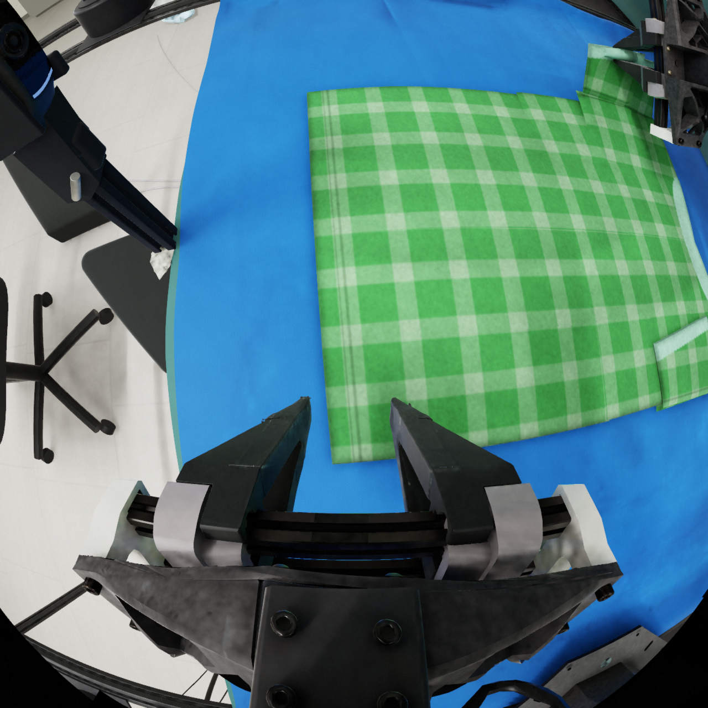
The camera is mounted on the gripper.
The spot at pixel 61,500 lies at roughly 92 centimetres from the camera.
The scene depth at the spot at pixel 260,168 is 25 centimetres.
distance from the spot at pixel 211,510 to the spot at pixel 260,168 is roughly 26 centimetres
The distance from the spot at pixel 77,259 to the spot at pixel 142,370 is 57 centimetres.
The distance from the camera to the spot at pixel 211,510 is 8 centimetres.
The z-distance from the camera to the spot at pixel 625,452 is 23 centimetres.
Along the camera's viewing axis, the spot at pixel 142,370 is 97 centimetres out.
The spot at pixel 77,259 has a depth from the camera of 102 centimetres.
